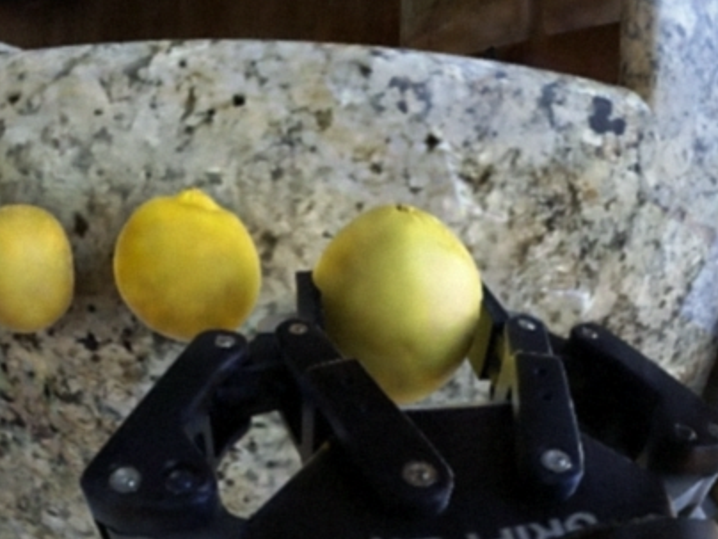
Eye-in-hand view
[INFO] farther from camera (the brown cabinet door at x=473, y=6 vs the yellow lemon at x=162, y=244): brown cabinet door
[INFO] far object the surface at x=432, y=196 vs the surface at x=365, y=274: surface at x=432, y=196
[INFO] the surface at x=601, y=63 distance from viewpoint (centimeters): 32
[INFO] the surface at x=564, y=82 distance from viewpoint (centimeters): 23
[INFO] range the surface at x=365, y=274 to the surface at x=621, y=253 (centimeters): 20
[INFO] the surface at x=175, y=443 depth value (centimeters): 8
